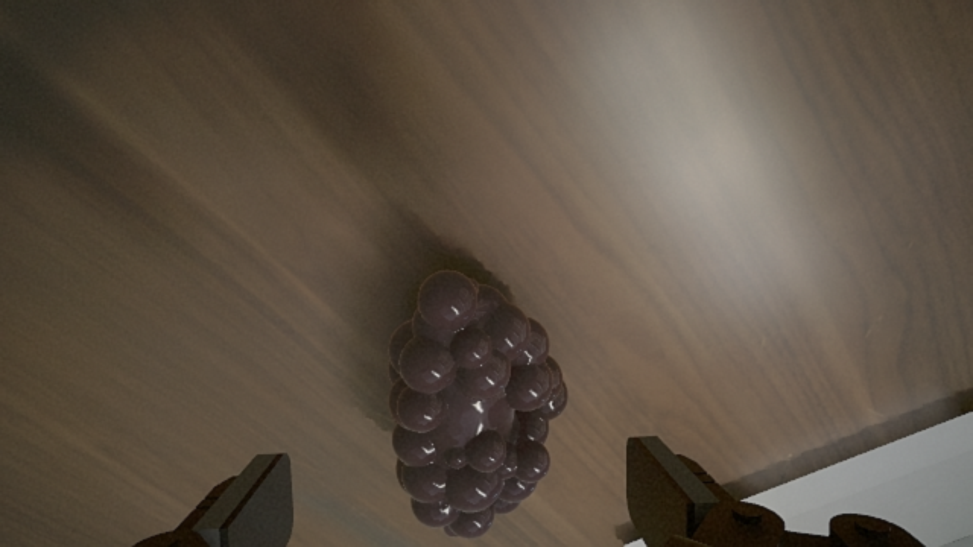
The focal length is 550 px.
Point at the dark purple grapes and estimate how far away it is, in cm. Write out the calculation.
Position in the image: (458, 461)
Endpoints: (435, 528), (500, 293)
Span in the image = √((500 − 435)² + (528 − 293)²) = 244 px
True span ≈ 9.8 cm
Distance from the camera = focal length × true span / span in the image = 550 × 9.8 / 244 = 22.1 cm
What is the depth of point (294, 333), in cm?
23.9
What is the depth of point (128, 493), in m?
0.281
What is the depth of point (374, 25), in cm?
17.9
